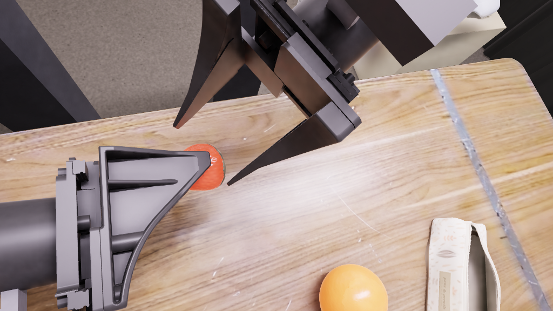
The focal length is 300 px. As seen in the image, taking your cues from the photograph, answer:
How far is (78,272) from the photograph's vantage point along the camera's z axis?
0.575 feet

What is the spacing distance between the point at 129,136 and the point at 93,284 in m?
0.255

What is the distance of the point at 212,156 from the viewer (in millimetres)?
252

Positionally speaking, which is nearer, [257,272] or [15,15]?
[257,272]

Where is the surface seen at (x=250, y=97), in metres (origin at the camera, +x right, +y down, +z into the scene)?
(-0.038, -0.086, 0.448)

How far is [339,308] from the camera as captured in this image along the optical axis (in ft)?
1.050

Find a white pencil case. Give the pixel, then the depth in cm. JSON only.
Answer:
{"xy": [459, 248], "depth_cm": 40.1}

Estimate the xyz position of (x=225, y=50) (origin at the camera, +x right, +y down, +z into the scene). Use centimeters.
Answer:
(-3.2, -6.7, 19.3)

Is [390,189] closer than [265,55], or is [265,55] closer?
[265,55]

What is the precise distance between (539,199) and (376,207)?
0.988ft

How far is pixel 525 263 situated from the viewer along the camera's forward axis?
459mm

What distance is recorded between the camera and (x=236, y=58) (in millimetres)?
228

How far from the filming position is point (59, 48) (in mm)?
1309

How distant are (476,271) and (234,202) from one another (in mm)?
359

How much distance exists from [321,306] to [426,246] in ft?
0.622

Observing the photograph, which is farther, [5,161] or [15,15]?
[15,15]

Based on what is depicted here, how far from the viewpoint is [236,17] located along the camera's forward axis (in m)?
0.169

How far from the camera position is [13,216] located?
0.593ft
